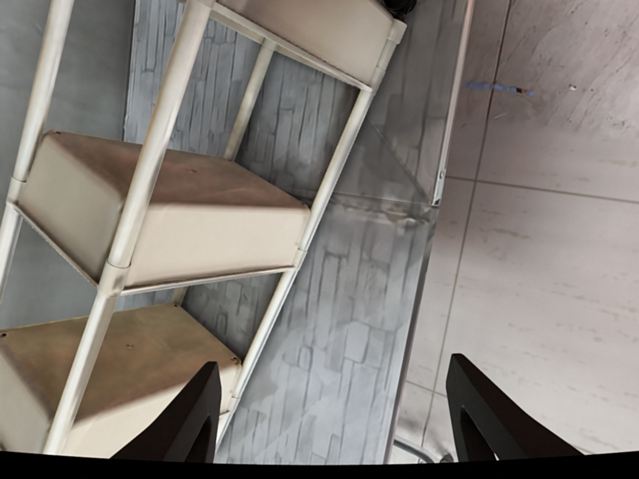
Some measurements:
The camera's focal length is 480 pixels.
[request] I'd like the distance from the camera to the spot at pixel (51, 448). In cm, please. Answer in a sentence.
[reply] Measured from the camera, the spot at pixel (51, 448) is 40.7 centimetres away.
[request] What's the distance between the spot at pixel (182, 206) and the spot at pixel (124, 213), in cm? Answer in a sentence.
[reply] The distance separating the spot at pixel (182, 206) and the spot at pixel (124, 213) is roughly 5.4 centimetres.
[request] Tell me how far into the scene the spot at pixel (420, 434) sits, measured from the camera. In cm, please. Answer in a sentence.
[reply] The spot at pixel (420, 434) has a depth from the camera of 100.7 centimetres.
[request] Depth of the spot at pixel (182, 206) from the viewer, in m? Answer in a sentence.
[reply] The camera is separated from the spot at pixel (182, 206) by 0.389 metres.
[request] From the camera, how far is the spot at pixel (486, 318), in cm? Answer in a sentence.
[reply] Looking through the camera, the spot at pixel (486, 318) is about 92.7 centimetres away.
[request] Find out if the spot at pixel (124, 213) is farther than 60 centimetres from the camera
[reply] No
